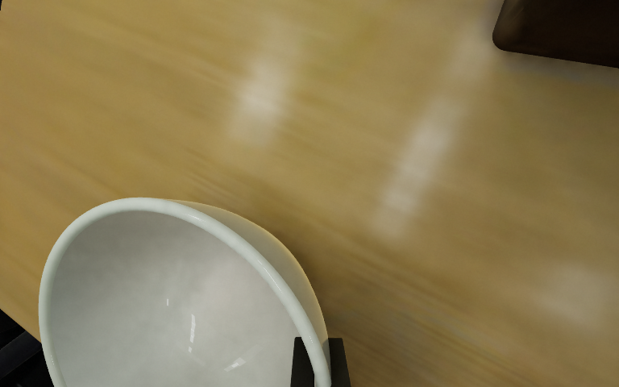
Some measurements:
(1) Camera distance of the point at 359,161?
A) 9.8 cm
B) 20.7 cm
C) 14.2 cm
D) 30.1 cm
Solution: C
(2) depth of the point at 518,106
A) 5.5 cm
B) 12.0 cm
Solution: B
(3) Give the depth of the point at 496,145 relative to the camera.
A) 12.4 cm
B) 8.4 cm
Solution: A
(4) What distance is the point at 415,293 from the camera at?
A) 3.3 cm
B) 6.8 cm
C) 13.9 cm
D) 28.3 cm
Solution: C
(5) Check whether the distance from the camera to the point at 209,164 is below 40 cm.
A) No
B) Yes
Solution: B
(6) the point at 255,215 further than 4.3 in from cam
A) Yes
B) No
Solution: A
